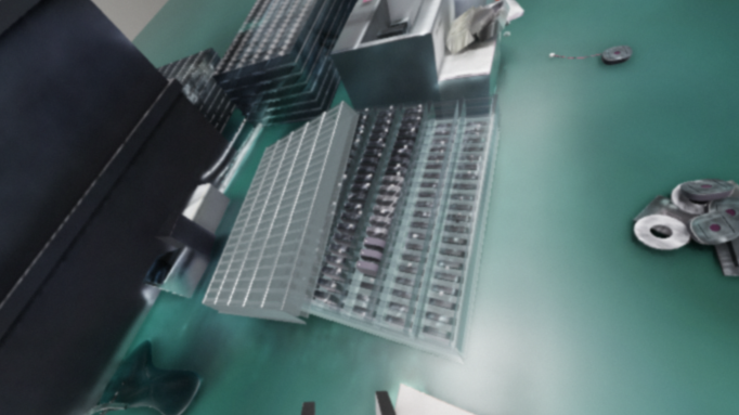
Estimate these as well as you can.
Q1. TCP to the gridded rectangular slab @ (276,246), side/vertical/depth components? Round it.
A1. left: 7 centimetres, up: 7 centimetres, forward: 18 centimetres

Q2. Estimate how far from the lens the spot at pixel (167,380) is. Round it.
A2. ~39 centimetres

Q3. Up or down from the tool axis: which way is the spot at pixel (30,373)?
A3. down

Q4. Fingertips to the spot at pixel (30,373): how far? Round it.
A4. ~45 centimetres

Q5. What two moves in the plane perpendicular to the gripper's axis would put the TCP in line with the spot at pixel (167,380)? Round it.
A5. left: 23 centimetres, down: 13 centimetres

